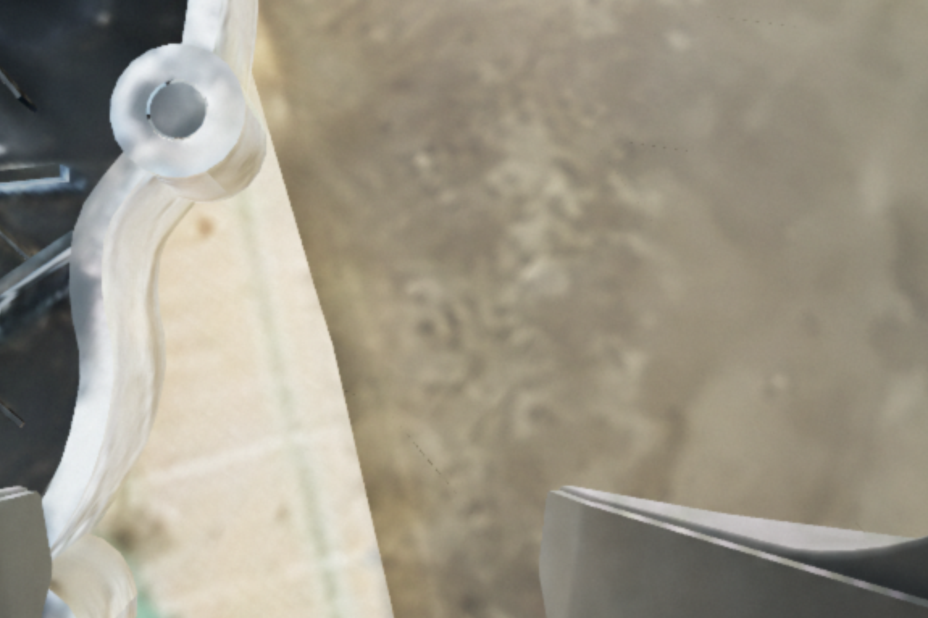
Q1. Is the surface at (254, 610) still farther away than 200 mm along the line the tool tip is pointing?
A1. Nope

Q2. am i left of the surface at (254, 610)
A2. Nope

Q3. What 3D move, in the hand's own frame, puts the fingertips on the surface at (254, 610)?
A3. 15 mm to the left, 122 mm down and 90 mm forward

